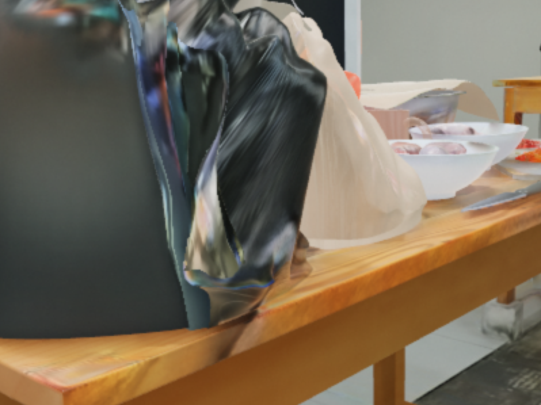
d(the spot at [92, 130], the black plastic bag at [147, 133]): 3cm
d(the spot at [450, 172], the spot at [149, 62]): 44cm
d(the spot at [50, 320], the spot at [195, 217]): 11cm
